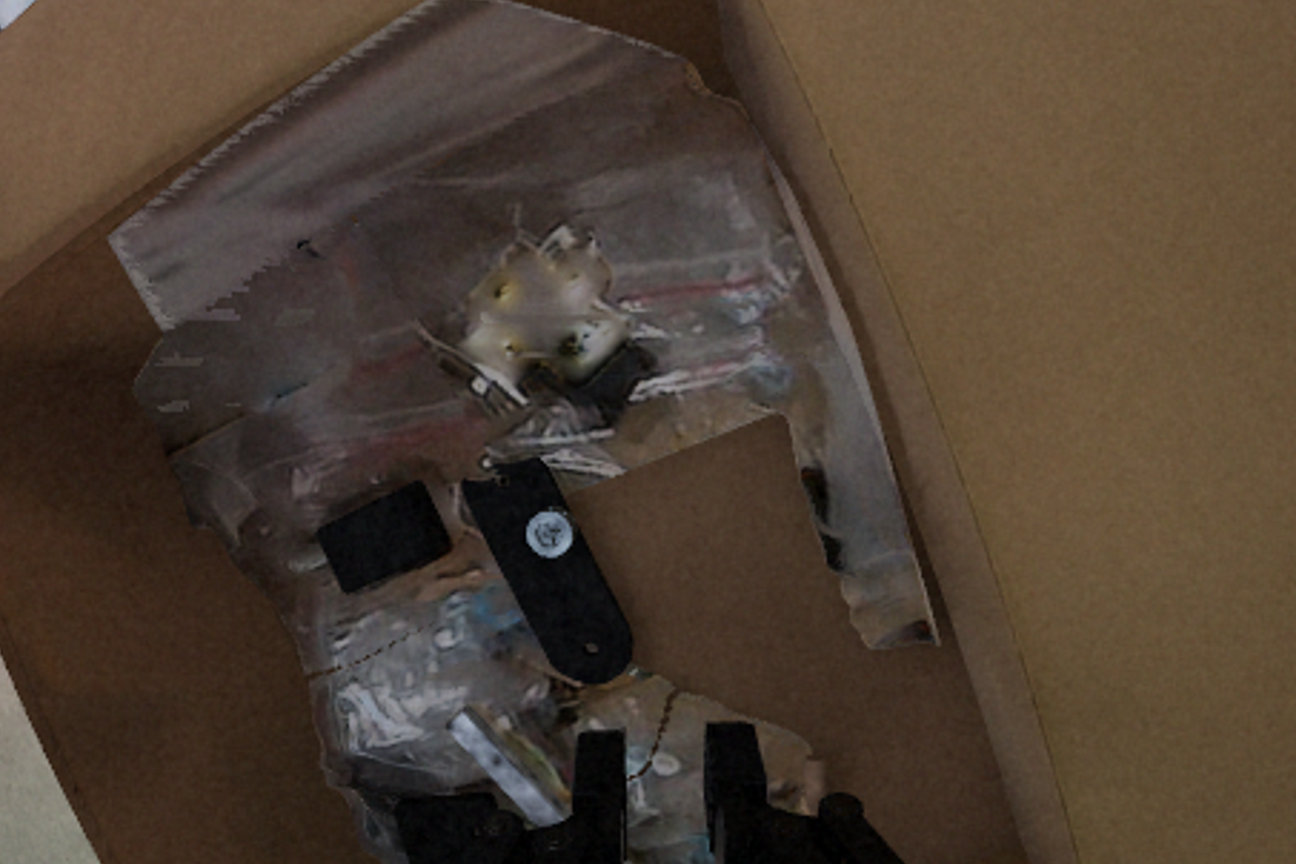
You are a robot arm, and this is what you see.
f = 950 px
Question: Am I right that the loose block @ (364, 533) is wider than 1.1 cm?
Answer: Yes.

Question: how big is the loose block @ (364, 533) lengthwise
Answer: About 4.0 cm.

